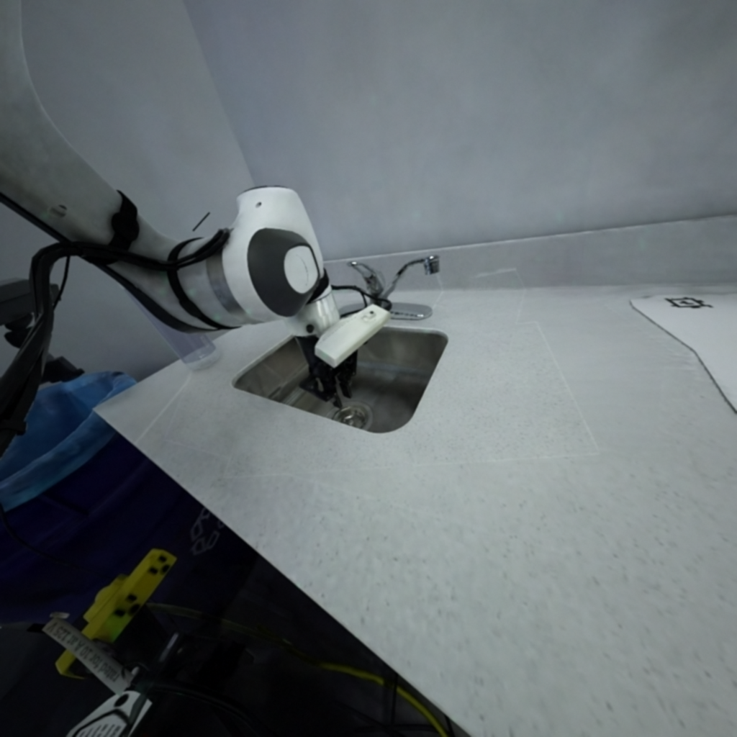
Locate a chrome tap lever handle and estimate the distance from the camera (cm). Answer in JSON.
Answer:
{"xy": [373, 281], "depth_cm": 49.4}

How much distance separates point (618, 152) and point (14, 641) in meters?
2.34

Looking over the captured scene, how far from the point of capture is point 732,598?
13.6cm

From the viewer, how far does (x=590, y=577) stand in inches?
6.03

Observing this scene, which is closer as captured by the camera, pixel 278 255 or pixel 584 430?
pixel 278 255

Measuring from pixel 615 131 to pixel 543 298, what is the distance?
24.9cm

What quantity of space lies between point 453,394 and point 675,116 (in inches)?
19.68

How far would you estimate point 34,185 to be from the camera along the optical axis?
0.499 feet

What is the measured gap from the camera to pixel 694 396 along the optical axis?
238 millimetres

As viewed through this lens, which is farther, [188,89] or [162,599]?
[162,599]

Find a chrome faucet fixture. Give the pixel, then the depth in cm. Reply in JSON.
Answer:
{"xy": [402, 309], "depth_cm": 52.6}

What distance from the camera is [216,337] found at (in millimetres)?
894

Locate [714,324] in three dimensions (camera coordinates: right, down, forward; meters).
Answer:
(0.469, -0.060, 0.311)

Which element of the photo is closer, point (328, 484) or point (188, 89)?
point (328, 484)

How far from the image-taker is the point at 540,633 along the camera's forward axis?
0.14 metres

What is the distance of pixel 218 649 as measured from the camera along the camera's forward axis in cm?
28.3

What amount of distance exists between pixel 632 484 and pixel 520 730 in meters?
0.18

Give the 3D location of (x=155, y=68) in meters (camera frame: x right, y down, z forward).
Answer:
(-0.503, -0.711, 0.543)

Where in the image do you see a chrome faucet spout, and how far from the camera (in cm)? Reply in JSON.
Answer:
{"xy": [429, 262], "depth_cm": 33.5}

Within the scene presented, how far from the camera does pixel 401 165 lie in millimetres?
500
